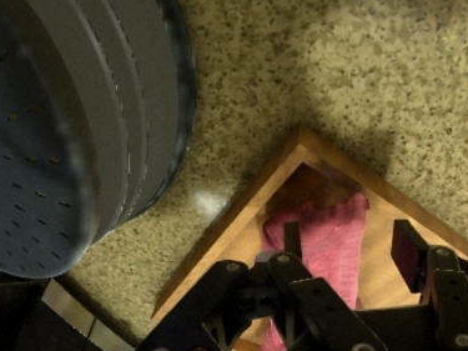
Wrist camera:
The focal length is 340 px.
end effector to the wooden tray wall at <237, 211> axial: 4.3 cm
the spot at <200, 254> depth estimate: 24.9 cm
the wooden tray wall at <237, 211> left/right of gripper: left
the spot at <200, 254> L/R of the gripper: left
